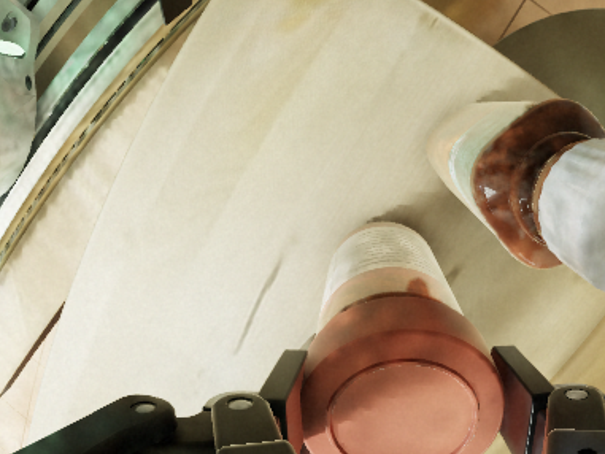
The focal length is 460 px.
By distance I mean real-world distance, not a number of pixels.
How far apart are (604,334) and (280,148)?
0.646 feet

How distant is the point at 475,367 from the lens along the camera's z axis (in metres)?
0.103

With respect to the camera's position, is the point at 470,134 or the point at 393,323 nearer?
the point at 393,323

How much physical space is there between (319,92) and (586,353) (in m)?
0.197

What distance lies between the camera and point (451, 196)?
0.208 meters

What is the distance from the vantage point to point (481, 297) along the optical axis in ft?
0.719

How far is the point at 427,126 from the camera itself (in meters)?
0.202

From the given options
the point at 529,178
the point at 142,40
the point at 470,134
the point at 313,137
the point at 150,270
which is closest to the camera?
the point at 529,178

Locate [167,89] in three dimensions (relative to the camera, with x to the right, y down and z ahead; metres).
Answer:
(-0.069, -0.067, 0.215)

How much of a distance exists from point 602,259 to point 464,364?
4.8 centimetres

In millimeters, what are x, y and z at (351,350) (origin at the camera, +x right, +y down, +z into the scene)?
(11, 29, 105)

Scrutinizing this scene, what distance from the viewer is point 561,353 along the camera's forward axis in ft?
0.726

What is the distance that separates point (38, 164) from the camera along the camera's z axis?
29.9 cm

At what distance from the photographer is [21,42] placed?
0.266m

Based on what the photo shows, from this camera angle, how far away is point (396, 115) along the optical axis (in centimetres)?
20.2

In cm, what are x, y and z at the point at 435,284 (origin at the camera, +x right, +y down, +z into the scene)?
(4.3, 1.9, 14.2)

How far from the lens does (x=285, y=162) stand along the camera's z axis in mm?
216

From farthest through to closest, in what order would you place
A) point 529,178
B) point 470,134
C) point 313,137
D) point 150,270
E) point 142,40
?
point 142,40 → point 150,270 → point 313,137 → point 470,134 → point 529,178

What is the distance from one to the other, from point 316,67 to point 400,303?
5.07 inches

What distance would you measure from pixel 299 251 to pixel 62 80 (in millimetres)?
210

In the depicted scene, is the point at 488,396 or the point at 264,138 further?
the point at 264,138

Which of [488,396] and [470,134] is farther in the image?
[470,134]

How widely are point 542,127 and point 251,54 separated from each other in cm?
14.8
